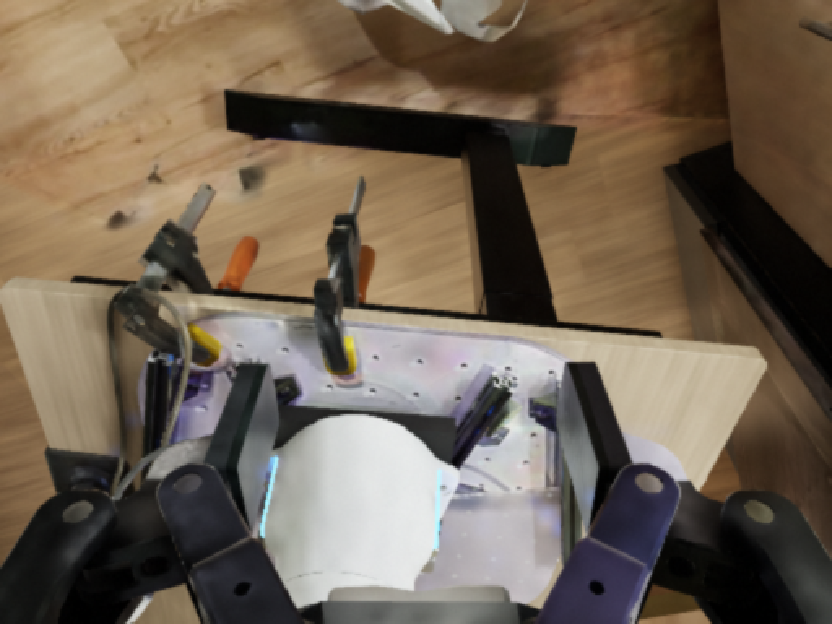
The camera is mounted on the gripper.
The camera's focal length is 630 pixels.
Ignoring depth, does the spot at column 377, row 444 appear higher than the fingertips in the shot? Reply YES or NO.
NO.

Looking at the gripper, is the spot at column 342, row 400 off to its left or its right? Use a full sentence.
With respect to the fingers, the spot at column 342, row 400 is located on the left.

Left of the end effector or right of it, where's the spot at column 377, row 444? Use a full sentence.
In the photo, the spot at column 377, row 444 is found to the left of the gripper.

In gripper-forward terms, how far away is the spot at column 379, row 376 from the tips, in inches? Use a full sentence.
In the pointing direction, the distance still to close between the jaws and the spot at column 379, row 376 is 12.6 inches.

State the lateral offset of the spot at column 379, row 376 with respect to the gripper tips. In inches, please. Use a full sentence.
The side offset from the fingertips to the spot at column 379, row 376 works out to 1.3 inches to the left.

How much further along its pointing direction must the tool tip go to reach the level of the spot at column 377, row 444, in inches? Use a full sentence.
The forward offset of the spot at column 377, row 444 from the gripper's fingertips along the tool axis is 10.0 inches.

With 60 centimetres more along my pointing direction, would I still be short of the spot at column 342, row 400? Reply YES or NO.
NO

